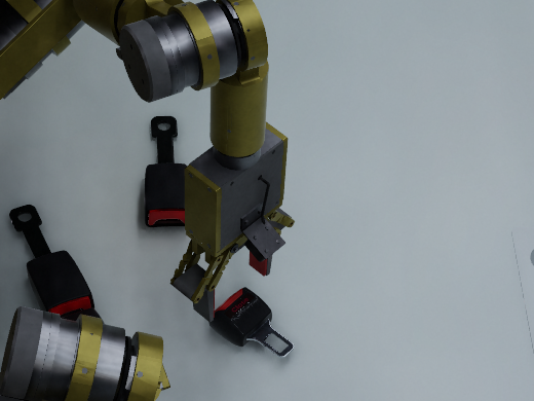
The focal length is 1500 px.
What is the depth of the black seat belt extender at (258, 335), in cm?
155.7
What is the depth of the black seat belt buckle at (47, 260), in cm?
153.4
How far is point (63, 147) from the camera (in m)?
1.657
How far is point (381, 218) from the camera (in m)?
1.630
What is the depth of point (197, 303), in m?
1.460
